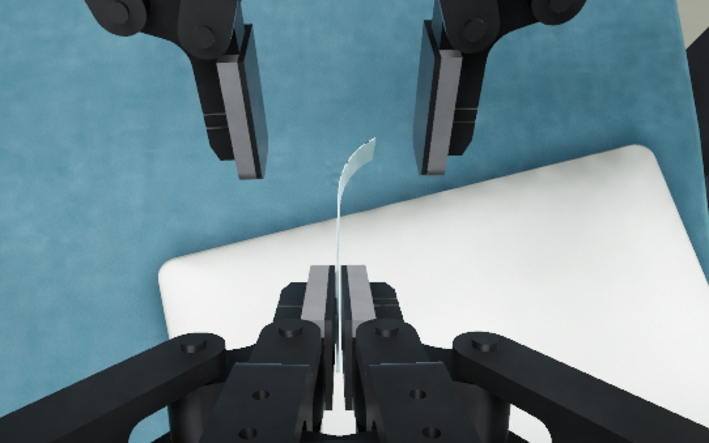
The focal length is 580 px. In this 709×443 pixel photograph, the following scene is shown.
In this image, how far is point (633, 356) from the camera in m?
0.324

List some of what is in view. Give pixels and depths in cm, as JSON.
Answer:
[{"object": "light blue strip", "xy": [364, 153], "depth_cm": 17.3}]

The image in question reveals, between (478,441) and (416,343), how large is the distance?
36 millimetres

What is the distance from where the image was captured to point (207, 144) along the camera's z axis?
1.214 feet

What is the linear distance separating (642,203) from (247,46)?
28.4 centimetres

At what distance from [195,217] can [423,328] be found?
153mm

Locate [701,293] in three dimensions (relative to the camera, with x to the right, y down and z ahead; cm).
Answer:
(19.7, 4.1, 33.6)

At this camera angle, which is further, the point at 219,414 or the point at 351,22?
the point at 351,22

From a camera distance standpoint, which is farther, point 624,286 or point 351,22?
point 351,22

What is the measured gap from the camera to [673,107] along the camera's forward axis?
383 millimetres

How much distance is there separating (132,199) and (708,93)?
0.521 meters

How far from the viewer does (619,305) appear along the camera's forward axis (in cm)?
33.2

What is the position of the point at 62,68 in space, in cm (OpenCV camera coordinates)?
(-19.5, -10.2, 38.3)

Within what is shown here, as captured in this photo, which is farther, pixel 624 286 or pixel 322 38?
pixel 322 38

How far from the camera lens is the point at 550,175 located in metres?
0.352

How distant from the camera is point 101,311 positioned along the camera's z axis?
13.32 inches

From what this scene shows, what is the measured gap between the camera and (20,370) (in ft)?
1.075

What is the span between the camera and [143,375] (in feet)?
0.320
